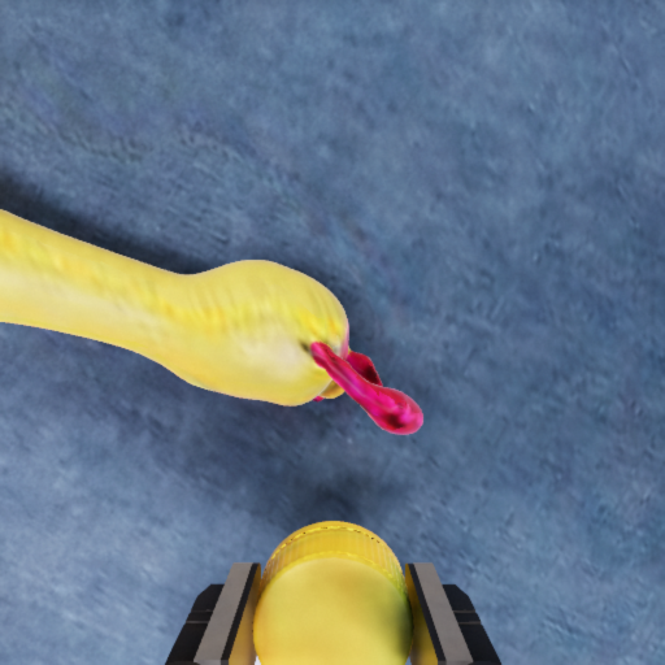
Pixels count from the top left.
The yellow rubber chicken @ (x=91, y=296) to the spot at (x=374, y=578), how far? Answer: 0.099 m
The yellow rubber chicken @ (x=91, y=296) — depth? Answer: 0.120 m
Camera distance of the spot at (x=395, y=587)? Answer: 0.111 m
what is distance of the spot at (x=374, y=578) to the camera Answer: 0.110 m
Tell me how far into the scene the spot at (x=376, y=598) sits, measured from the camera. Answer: 0.111 m
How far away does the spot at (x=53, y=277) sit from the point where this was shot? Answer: 0.120 m
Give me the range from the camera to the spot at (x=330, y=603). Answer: 0.111 m
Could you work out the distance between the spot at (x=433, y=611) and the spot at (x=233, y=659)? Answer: 0.043 m
